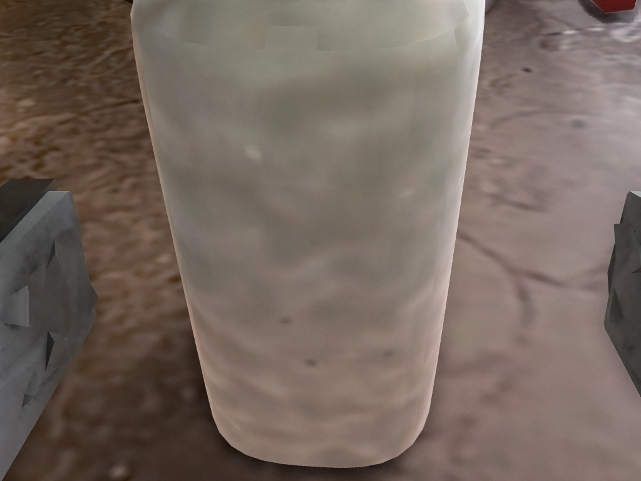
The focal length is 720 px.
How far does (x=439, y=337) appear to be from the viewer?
0.227 ft

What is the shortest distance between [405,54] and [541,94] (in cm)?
9.6

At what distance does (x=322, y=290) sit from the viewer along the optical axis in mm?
56

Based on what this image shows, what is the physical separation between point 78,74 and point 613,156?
0.329 ft

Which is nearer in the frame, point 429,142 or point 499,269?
point 429,142

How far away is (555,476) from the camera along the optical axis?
0.250 ft

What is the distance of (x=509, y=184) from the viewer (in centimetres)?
11.3

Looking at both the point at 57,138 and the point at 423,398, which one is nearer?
the point at 423,398

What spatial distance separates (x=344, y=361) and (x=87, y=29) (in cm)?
12.2

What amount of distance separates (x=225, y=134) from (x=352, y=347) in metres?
0.02

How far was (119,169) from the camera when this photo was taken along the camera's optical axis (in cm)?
11.9

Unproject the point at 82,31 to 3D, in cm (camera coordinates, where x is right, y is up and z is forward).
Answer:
(-5.1, 4.5, 15.6)

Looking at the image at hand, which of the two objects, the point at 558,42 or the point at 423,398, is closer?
the point at 423,398

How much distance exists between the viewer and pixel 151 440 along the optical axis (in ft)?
0.27

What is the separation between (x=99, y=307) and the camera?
0.315 ft

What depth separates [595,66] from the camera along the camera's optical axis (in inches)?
5.49

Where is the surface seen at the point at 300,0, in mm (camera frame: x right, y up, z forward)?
(-1, 15, 44)
